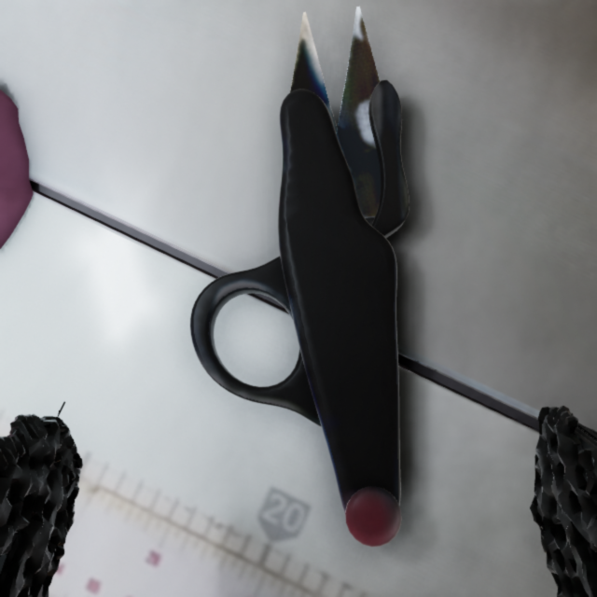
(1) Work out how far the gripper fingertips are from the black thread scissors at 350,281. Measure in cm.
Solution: 4.8 centimetres from the fingertips.
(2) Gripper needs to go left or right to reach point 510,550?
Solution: Right, as far as I can tell.
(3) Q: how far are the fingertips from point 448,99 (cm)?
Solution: The fingertips are 10.3 centimetres from point 448,99.
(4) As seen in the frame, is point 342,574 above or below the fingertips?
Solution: In the frame, point 342,574 is below the fingertips.
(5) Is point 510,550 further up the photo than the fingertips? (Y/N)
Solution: N.
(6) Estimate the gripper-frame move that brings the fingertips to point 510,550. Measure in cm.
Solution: It's 5.0 centimetres right, 5.1 centimetres down and 1.7 centimetres forward.
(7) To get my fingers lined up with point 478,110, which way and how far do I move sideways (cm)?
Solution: Roughly 4.6 centimetres right.
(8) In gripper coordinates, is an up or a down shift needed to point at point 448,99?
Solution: In the gripper's own frame, pointing straight at point 448,99 requires the gripper to move up.
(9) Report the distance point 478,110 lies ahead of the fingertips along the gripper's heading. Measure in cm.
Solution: Around 8.5 centimetres to go.
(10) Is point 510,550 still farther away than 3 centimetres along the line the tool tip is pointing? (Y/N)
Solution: N
